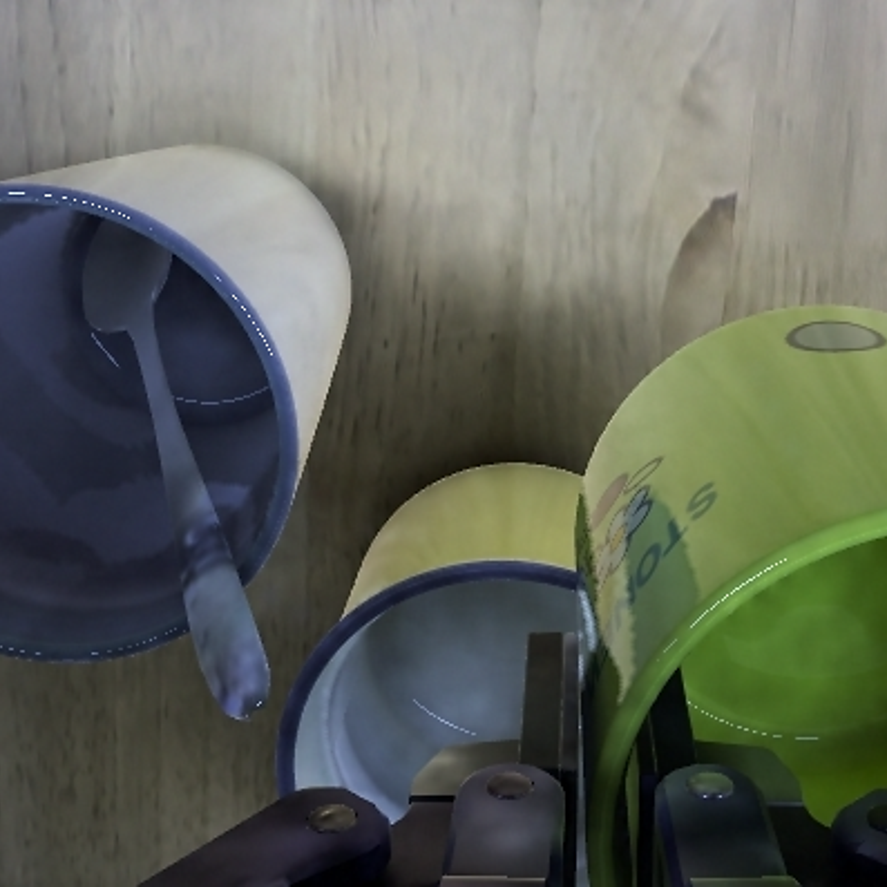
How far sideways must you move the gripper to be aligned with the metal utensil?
5.8 cm left.
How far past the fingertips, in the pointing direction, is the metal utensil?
About 3.5 cm.
